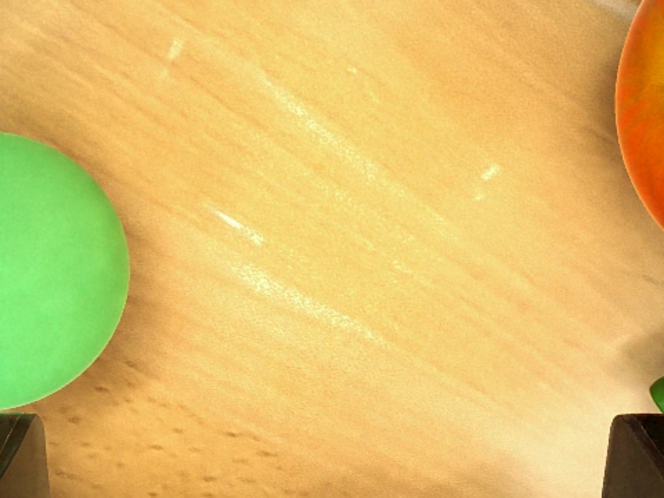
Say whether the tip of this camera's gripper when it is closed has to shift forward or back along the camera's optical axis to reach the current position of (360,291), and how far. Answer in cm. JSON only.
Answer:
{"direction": "forward", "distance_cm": 8.7}

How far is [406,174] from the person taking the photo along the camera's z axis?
208 millimetres

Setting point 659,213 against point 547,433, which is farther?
point 547,433

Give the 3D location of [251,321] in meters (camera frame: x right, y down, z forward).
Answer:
(-0.021, 0.019, 0.219)

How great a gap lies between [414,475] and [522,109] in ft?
0.33

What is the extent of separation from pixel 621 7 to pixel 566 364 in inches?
3.51

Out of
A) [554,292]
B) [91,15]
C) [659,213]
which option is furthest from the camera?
[554,292]

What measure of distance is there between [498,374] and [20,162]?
0.13 metres

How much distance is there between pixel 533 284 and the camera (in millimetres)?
217

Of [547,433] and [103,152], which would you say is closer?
[103,152]

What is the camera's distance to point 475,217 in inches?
8.32

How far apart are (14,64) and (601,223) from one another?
146 millimetres

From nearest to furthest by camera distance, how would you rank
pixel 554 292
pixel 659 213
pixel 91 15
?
pixel 659 213
pixel 91 15
pixel 554 292

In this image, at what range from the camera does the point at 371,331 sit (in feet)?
0.72

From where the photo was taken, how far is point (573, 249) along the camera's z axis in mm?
214

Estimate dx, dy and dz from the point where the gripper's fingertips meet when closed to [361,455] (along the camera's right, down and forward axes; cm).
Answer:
(1.0, 2.7, 10.3)

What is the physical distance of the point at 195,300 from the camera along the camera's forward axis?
217 millimetres

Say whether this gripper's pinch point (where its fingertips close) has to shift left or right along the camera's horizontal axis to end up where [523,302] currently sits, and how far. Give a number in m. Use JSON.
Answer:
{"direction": "right", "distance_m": 0.050}

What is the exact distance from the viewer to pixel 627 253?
21.5 cm

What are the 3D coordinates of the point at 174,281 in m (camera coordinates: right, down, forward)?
(-0.040, 0.008, 0.216)

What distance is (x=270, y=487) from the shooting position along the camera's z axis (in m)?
0.23

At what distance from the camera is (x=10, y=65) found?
198 mm

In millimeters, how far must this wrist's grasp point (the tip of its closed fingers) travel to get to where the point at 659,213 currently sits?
82

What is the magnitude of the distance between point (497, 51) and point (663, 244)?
0.06 m

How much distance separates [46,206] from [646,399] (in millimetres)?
159

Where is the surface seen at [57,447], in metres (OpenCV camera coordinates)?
(-0.075, 0.054, 0.230)
